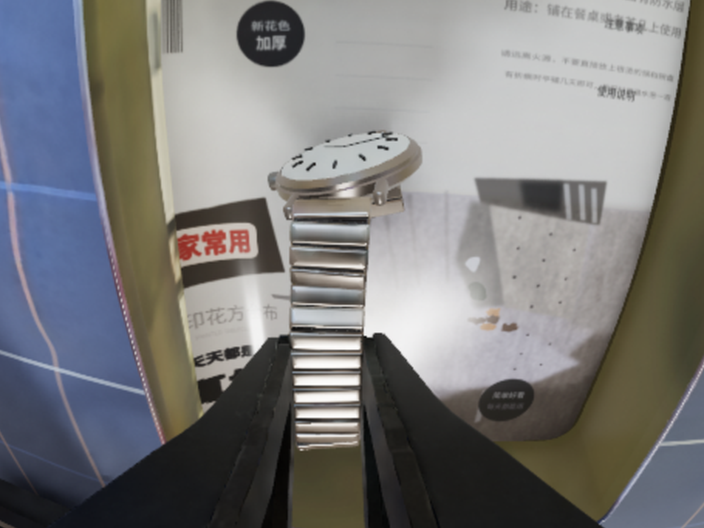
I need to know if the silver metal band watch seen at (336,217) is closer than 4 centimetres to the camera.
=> No.
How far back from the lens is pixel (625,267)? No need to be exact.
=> Around 14 centimetres.
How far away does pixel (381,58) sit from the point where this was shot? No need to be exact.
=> Around 12 centimetres.
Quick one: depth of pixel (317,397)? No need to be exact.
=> Around 9 centimetres.
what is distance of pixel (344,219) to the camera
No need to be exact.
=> Around 8 centimetres.
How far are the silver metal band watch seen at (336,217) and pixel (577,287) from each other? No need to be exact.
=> Around 10 centimetres.
